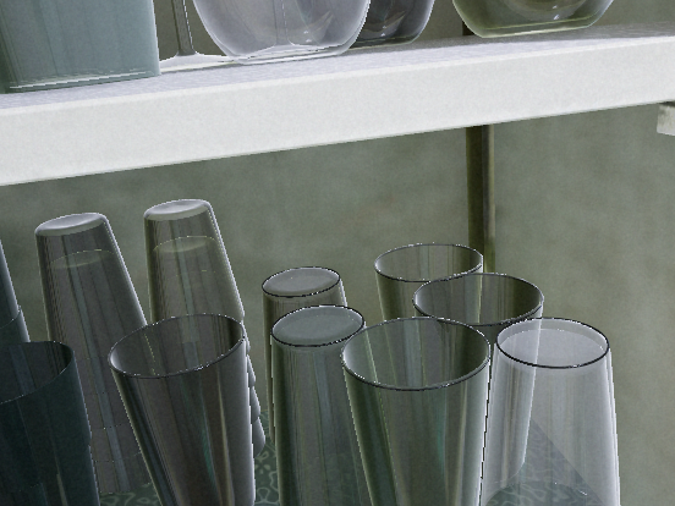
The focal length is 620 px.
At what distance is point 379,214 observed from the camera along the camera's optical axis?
0.535 meters

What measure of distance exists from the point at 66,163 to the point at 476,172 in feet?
1.334

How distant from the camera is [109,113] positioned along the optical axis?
0.600ft

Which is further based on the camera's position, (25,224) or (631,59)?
(25,224)

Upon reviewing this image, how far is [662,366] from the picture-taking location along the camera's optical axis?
0.336 metres

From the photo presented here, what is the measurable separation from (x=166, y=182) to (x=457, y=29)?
0.859 feet

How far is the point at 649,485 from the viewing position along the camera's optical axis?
1.190 ft

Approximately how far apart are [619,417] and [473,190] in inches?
9.00

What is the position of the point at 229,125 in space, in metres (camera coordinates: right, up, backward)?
(-0.033, 0.039, -0.189)

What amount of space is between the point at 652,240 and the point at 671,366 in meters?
0.067

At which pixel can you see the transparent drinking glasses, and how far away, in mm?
[442, 432], 338 mm

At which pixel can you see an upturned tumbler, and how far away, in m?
[561,405], 0.338 m

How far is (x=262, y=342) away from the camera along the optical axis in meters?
0.552

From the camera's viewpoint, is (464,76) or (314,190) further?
(314,190)

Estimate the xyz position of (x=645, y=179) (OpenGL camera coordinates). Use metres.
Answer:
(0.162, 0.039, -0.329)

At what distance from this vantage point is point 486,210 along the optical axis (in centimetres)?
54.3

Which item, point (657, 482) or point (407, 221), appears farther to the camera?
point (407, 221)

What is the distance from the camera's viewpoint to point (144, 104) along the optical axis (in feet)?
0.603

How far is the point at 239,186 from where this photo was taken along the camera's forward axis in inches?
19.96
